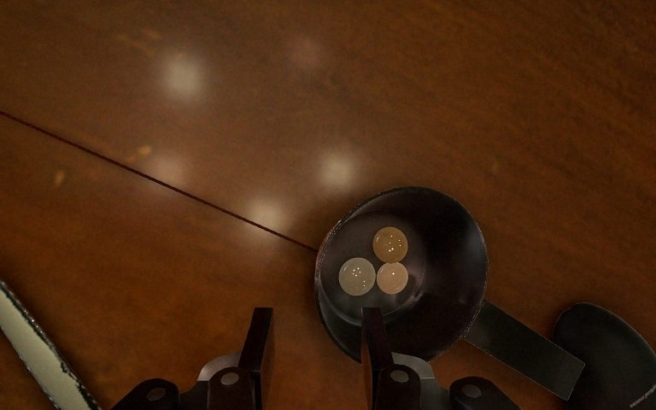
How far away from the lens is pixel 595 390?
0.270 m

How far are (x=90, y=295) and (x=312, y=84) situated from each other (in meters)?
0.152

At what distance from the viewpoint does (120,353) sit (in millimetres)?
231

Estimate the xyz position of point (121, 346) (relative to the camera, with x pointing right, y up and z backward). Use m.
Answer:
(-0.100, -0.069, -0.231)

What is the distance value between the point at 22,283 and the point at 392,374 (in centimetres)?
18.1

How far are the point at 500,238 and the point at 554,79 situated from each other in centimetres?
10.5

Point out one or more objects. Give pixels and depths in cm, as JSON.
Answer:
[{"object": "pebble", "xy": [392, 237], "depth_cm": 25.5}]

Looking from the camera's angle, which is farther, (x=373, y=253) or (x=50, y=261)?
(x=373, y=253)

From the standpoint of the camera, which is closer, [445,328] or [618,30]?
[445,328]

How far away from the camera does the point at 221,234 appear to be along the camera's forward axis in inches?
9.55

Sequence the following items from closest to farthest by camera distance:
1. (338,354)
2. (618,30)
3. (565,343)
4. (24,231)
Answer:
1. (24,231)
2. (338,354)
3. (565,343)
4. (618,30)

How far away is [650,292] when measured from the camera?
1.031ft

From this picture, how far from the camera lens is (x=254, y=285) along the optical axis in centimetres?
24.7

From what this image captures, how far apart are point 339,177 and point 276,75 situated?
6.3cm

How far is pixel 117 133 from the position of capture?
0.753 ft

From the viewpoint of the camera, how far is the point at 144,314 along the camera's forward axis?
0.233m

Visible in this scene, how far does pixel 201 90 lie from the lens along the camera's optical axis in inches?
9.43

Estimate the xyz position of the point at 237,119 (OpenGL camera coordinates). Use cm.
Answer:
(-4.6, 4.4, -24.4)
